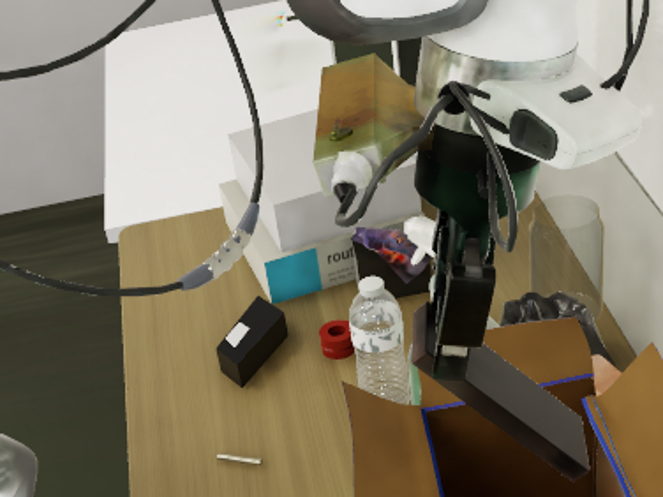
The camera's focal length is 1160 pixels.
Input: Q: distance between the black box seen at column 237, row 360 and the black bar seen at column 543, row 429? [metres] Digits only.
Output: 0.74
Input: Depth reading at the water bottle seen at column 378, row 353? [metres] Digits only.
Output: 1.36
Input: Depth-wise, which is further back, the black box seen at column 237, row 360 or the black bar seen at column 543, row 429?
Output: black box
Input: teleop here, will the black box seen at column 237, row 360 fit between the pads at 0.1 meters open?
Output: yes
